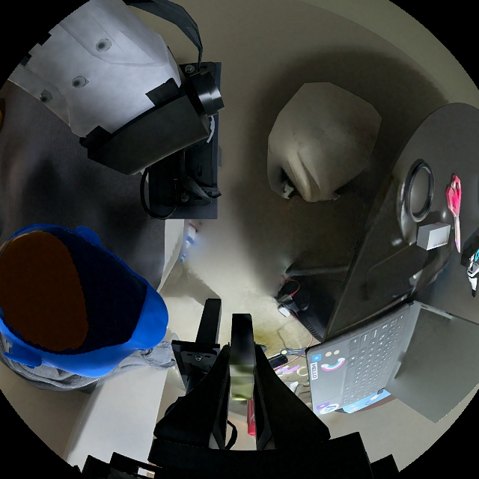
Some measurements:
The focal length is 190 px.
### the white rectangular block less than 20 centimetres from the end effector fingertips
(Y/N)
N

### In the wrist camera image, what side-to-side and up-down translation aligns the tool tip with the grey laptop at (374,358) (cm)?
Right 25.7 centimetres and down 19.3 centimetres

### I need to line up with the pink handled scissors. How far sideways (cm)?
Right 36.6 centimetres

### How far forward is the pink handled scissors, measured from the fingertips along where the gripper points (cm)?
10.2 centimetres

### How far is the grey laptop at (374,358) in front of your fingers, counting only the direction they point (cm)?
9.5 centimetres

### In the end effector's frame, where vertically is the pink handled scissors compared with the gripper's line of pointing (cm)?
Up 11.7 centimetres

